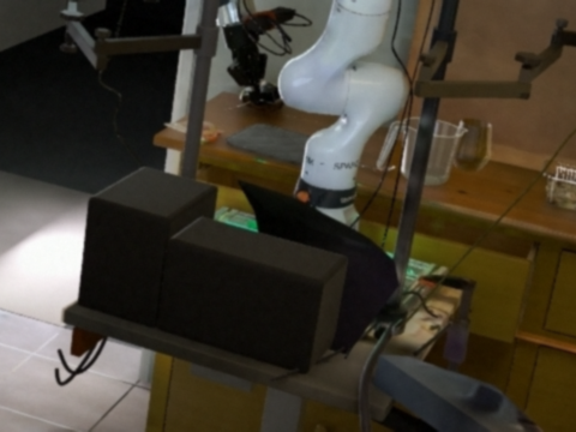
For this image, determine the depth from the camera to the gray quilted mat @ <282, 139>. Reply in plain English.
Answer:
In this image, the depth of the gray quilted mat @ <282, 139> is roughly 3.22 meters.
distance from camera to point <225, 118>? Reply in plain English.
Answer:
From the viewpoint of this photo, point <225, 118> is 3.36 meters away.
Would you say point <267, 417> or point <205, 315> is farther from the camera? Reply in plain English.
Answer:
When point <267, 417> and point <205, 315> are compared by camera distance, the farther is point <267, 417>.
